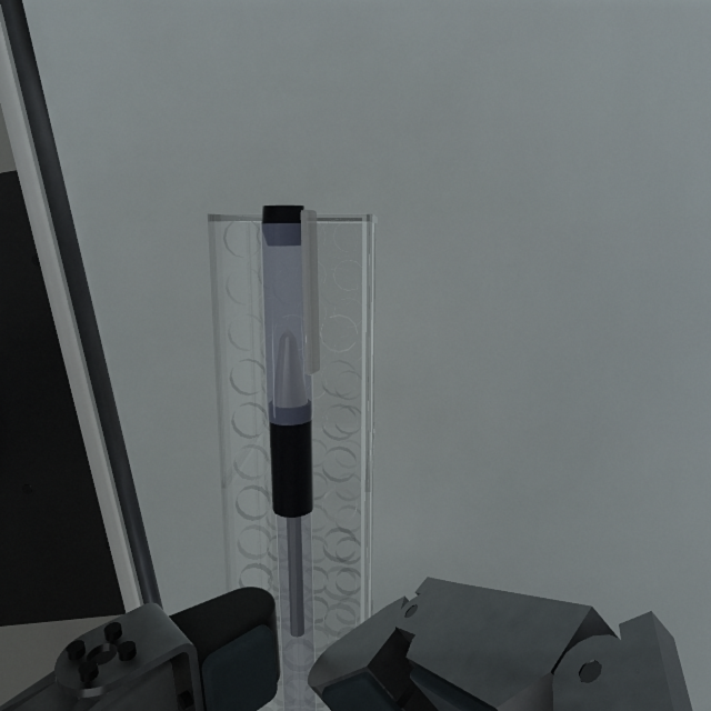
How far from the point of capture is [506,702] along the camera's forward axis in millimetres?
94

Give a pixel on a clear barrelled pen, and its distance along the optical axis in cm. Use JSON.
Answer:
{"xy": [291, 300], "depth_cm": 13.4}

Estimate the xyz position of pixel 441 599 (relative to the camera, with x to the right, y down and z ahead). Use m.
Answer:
(0.020, 0.056, 0.135)

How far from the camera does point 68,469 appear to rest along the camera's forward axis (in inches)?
28.80

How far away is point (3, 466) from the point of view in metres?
0.736

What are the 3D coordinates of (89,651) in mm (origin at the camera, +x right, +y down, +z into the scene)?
(-59, 65, 129)

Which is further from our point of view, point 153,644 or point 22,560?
point 22,560

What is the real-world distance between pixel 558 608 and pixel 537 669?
0.013 m

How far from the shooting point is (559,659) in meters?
0.094

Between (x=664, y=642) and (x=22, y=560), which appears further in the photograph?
(x=22, y=560)

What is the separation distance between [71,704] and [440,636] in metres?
0.077

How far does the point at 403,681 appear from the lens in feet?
0.452

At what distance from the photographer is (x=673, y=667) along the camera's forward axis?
81 mm

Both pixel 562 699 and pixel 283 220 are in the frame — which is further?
pixel 283 220

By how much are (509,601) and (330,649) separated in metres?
0.062

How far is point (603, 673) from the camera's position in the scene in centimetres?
8.5

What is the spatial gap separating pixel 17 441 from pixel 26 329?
0.144 m

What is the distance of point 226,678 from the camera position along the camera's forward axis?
13.7 cm
